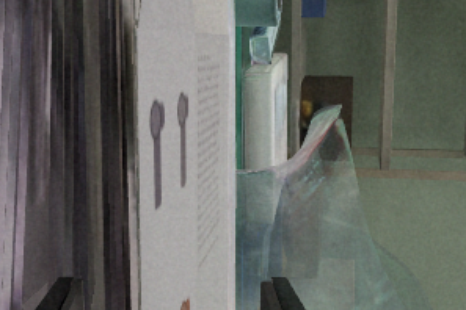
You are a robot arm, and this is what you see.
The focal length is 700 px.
finger alignment to the spot at (218, 143) = 0.7 inches right / 1.1 inches up
finger alignment to the spot at (93, 24) = 1.1 inches left / 3.0 inches up
fingertip-to-white cardboard box blank at (173, 237) distance = 1.3 inches
the spot at (93, 24) axial distance ahead of gripper = 2.5 inches
approach-axis distance from the jaw tips to the spot at (218, 143) = 4.4 inches
